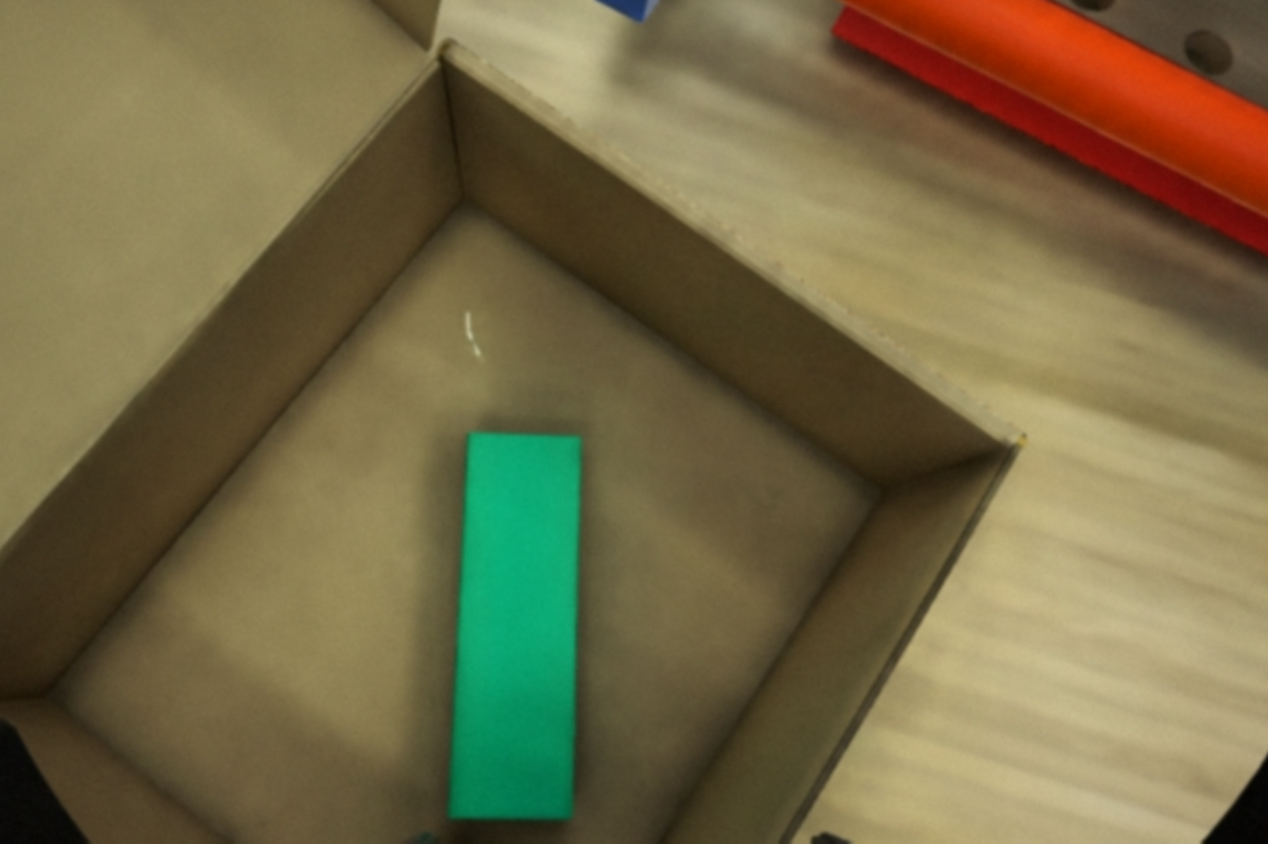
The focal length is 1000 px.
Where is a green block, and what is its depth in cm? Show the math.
Pixel: (508, 493)
Endpoints: (509, 819), (520, 435)
Span in the image = √((520 - 509)² + (819 - 435)²) = 384 px
Physical span ≈ 8.9 cm
Depth = focal length × physical span / span in the image = 1000 × 8.9 / 384 = 23.2 cm
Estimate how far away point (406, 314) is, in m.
0.27
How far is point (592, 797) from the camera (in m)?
0.24
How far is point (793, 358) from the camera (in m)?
0.23
